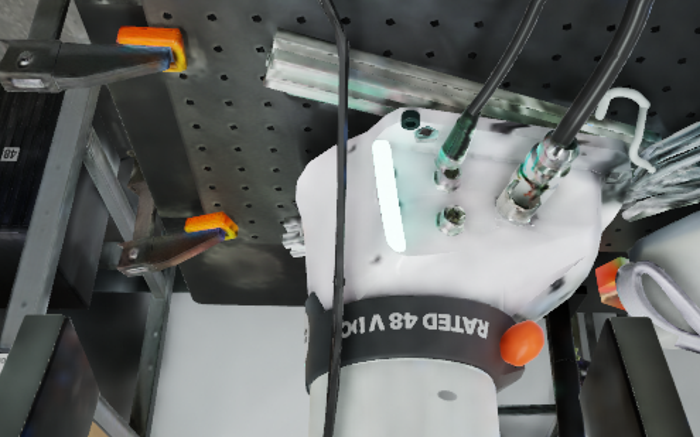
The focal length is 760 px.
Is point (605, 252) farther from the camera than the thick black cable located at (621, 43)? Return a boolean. True
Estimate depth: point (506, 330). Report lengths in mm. 440 mm
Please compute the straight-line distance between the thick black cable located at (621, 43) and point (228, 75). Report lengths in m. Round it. 0.23 m
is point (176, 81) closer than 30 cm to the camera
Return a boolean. False
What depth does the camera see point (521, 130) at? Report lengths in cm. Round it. 46 cm
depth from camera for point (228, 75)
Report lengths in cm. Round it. 48 cm
